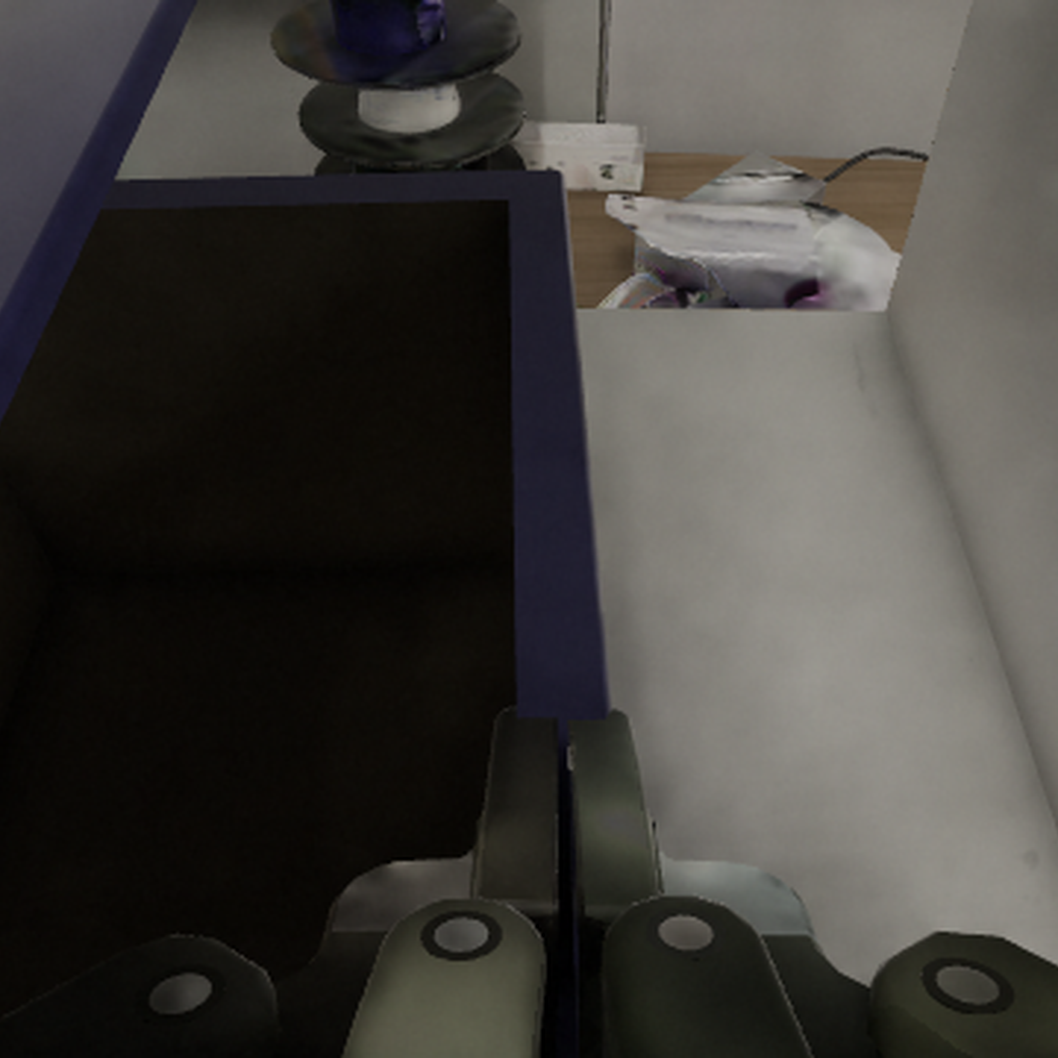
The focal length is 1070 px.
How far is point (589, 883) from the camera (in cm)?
8.7
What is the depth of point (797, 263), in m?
0.883
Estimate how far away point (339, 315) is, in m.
0.204
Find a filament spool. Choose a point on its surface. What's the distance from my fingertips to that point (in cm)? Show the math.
Where the fingertips would meet: at (564, 790), depth ≈ 12.3 cm
Filament spool: at (448, 113), depth ≈ 93.2 cm
Ahead = object depth - fingertip depth = 93.2 - 12.3 = 80.9 cm
Right of the fingertips ≈ -8.8 cm
Down from the fingertips ≈ -39.4 cm
Straight-line distance = √(ahead² + right² + down²) = √(80.9² + (-8.8)² + (-39.4)²) = 90.4 cm
